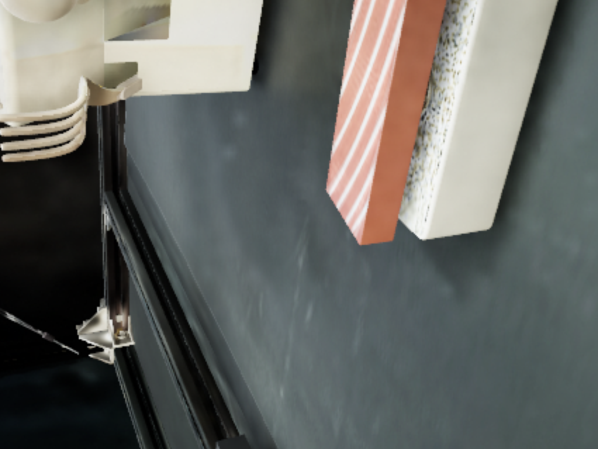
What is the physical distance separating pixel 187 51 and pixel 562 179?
0.179 meters

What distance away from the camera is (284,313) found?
13.15 inches

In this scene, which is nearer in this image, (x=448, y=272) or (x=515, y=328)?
(x=515, y=328)

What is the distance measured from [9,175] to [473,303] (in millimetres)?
513

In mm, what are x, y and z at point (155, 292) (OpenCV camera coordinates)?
(-103, 49, 531)

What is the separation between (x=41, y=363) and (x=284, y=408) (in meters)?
0.436

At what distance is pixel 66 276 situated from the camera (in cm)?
69.6

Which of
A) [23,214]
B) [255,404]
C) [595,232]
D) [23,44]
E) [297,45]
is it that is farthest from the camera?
[23,214]

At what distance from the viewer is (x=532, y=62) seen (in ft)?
0.538

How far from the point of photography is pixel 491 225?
188 millimetres

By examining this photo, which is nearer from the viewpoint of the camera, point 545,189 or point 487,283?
point 545,189

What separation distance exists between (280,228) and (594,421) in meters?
0.183

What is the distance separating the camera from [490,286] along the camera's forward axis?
7.61 inches

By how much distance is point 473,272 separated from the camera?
7.85 inches

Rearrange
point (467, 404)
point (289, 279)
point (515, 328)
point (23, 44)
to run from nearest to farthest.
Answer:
point (515, 328), point (467, 404), point (23, 44), point (289, 279)

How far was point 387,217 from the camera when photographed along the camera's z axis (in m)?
0.184

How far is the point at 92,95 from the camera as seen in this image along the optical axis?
284mm

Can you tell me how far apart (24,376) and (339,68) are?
0.561 metres

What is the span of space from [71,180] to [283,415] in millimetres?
374

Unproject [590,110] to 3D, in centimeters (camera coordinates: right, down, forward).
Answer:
(6.2, -2.4, 15.5)

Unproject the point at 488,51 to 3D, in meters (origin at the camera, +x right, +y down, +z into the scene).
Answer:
(0.041, -0.037, 0.157)

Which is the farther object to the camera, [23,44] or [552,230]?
[23,44]

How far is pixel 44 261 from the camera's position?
0.677 m
